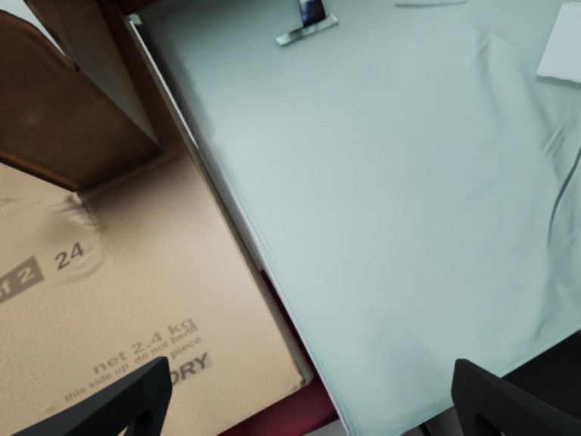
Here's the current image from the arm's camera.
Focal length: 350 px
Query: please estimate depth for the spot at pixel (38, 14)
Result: 0.191 m
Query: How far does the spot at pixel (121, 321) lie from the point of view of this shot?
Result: 0.335 m
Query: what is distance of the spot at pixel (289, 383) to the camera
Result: 0.318 m
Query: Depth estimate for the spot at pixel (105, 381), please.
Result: 0.324 m
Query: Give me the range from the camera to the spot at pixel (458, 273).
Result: 0.368 m
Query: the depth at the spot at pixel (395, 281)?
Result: 0.371 m
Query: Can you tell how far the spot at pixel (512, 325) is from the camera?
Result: 0.354 m
